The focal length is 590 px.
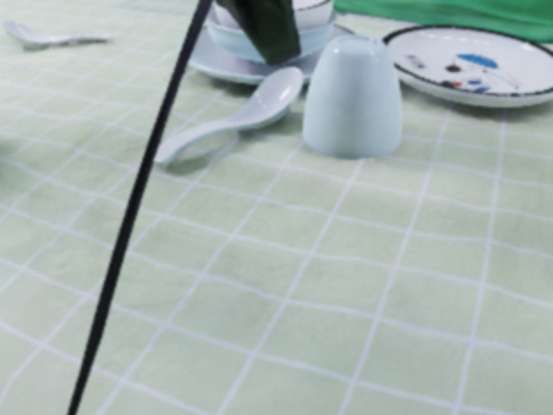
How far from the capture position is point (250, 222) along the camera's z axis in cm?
34.9

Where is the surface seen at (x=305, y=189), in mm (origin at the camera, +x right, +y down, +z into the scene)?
(19, -12, 377)

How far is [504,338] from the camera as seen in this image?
0.27 m

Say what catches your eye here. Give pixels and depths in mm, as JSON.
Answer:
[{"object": "light blue cup", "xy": [351, 113], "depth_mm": 389}, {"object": "plain white spoon", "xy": [259, 111], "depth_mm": 459}, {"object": "white plate", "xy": [453, 55], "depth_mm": 564}]

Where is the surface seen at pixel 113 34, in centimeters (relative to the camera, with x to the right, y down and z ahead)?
(-18.7, -19.2, 63.0)

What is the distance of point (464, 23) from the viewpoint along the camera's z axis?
647 mm

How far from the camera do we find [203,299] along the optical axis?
296 millimetres

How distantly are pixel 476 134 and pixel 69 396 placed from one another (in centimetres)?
34.5

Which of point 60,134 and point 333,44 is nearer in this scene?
point 333,44

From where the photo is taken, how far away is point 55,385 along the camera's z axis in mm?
248

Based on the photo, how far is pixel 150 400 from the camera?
24.5 centimetres

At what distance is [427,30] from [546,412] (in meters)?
0.46

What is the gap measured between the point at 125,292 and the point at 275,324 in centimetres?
8.0

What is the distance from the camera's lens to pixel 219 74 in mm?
483

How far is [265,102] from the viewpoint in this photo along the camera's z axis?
46.3 cm

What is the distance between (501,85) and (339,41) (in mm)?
197
